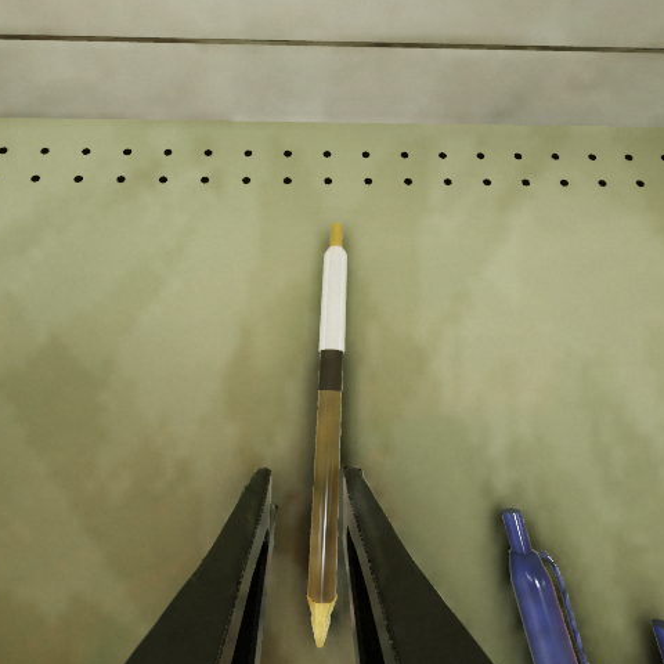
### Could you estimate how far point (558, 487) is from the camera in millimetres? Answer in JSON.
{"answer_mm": 119}

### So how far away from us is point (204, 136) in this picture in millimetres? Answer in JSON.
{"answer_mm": 148}

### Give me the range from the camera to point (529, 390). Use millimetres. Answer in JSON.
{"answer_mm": 127}

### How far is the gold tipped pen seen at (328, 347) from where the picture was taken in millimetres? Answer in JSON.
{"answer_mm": 115}

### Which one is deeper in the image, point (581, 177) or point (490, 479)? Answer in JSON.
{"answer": "point (581, 177)"}

